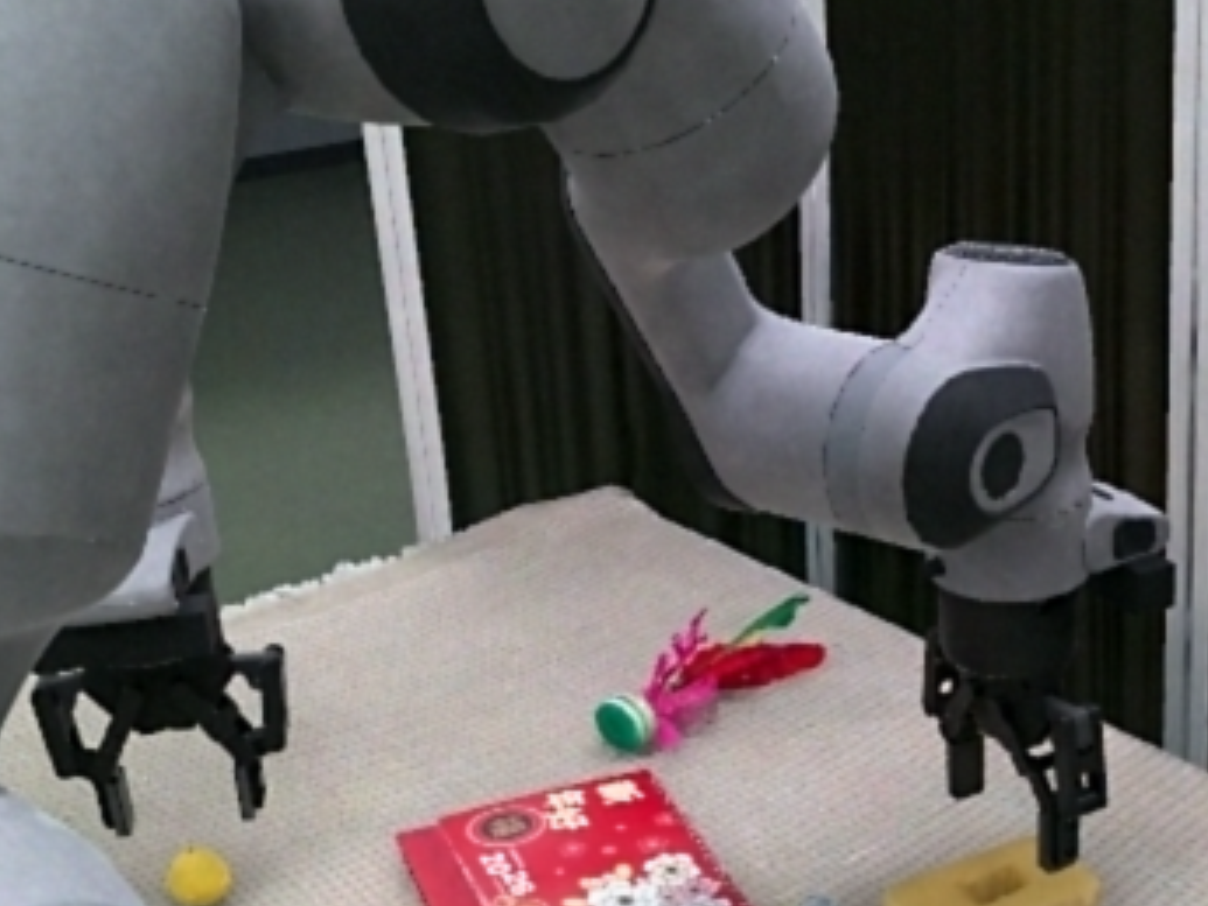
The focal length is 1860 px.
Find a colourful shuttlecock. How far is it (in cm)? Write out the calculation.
Location: (712, 666)
Opposite edges: (599, 726), (790, 621)
Span in pixels = √((790 - 599)² + (726 - 621)²) = 218 px
True span ≈ 15.5 cm
Depth = focal length · true span / span in pixels = 1860 · 15.5 / 218 = 132.2 cm
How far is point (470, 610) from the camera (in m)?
1.511
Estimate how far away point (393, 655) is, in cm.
143.9
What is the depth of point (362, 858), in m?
1.173
